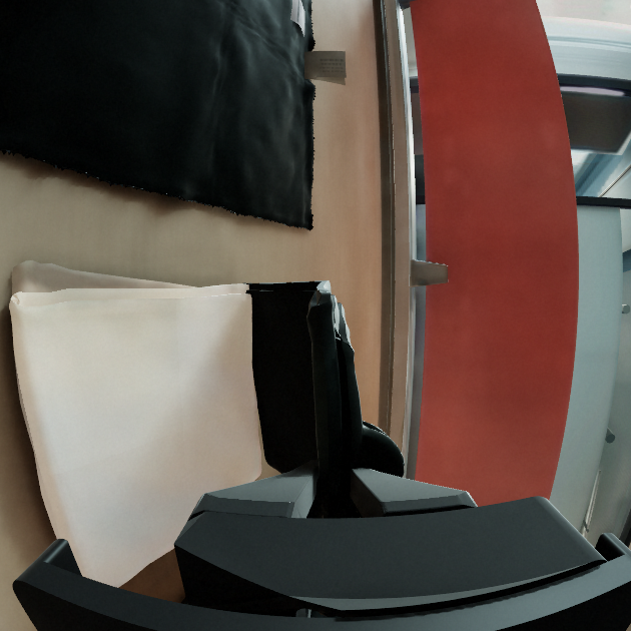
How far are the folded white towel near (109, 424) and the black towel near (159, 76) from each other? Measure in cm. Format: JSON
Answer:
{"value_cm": 17.5}
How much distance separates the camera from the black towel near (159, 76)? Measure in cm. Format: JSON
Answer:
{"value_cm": 15.8}
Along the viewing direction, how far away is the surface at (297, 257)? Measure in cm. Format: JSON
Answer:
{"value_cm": 34.1}
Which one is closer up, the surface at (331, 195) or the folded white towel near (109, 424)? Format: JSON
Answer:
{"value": "folded white towel near (109, 424)"}
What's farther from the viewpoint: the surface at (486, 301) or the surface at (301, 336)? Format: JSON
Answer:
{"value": "surface at (486, 301)"}
